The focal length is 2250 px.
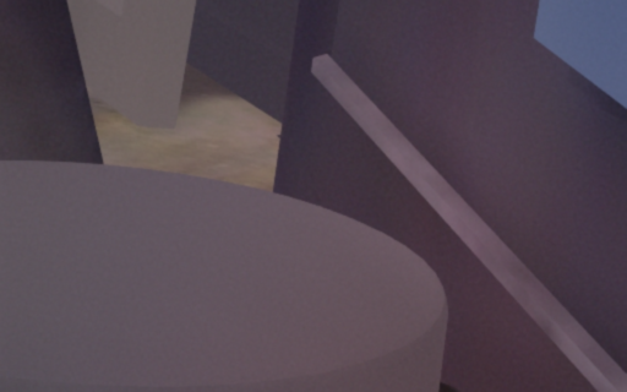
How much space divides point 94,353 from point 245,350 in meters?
0.03

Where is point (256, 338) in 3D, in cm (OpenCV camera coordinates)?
(-1.3, 3.2, 49.9)

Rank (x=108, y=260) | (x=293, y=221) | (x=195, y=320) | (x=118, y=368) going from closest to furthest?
(x=118, y=368) → (x=195, y=320) → (x=108, y=260) → (x=293, y=221)

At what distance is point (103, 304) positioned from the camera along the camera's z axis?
51.1 centimetres

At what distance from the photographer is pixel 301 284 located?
0.54 metres

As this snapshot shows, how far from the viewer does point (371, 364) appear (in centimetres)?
49.7

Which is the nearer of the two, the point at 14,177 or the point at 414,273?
the point at 414,273

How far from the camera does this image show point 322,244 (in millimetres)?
574

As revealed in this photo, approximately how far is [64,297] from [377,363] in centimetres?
7.4

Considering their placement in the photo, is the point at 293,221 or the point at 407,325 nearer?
the point at 407,325

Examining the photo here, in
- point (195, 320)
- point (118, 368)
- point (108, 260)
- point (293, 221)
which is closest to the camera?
point (118, 368)

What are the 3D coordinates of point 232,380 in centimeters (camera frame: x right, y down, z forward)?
(-1.7, 3.9, 47.4)

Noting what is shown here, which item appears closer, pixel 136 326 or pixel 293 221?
pixel 136 326

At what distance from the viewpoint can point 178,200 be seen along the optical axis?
600 millimetres

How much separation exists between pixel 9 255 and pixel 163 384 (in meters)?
0.09

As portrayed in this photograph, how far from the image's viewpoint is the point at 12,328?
489 mm

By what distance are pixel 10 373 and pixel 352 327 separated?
0.283ft

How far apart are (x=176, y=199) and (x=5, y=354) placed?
0.444 ft

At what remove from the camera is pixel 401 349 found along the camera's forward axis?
507 millimetres

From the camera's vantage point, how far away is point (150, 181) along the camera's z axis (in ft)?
2.02

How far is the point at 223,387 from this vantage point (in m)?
0.47

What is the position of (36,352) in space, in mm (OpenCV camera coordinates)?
(-59, 33, 476)
